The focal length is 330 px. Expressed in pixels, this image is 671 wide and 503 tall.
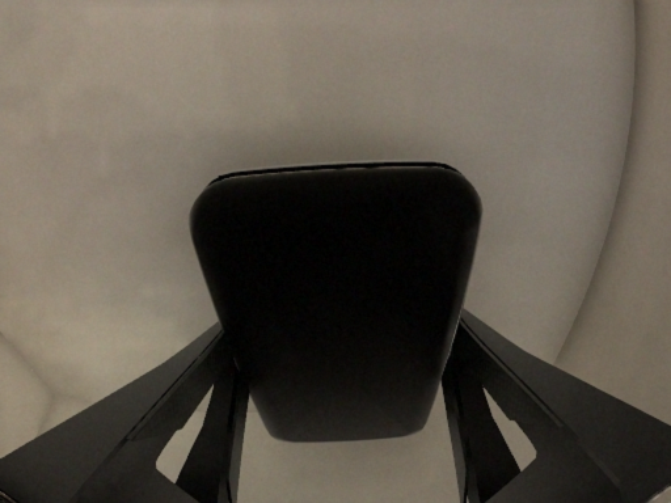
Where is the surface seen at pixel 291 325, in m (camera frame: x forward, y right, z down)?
(0.076, -0.010, 0.018)

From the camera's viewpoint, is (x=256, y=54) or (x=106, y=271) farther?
(x=106, y=271)

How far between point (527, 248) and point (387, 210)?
0.221 ft

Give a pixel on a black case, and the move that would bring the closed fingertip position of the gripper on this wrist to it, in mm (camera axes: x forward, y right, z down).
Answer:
(330, 256), offset (-33, -3, -23)

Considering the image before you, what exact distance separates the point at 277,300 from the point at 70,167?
0.08 m

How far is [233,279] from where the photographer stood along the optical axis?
68 millimetres

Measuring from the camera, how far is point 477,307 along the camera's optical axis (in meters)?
0.11

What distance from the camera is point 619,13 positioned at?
0.05 m

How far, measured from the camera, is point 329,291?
0.07 m

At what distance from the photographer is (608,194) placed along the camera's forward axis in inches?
3.44

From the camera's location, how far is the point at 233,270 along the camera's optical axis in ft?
0.22

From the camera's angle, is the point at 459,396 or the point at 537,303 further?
the point at 537,303

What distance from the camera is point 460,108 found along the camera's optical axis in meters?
0.07

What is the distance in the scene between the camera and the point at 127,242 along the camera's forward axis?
92 millimetres

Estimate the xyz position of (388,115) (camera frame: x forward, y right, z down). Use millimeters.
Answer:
(76, 13, -33)

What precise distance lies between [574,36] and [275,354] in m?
0.12

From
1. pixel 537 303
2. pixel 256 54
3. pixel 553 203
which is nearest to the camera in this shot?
pixel 256 54

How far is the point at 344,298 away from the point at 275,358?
0.091 ft
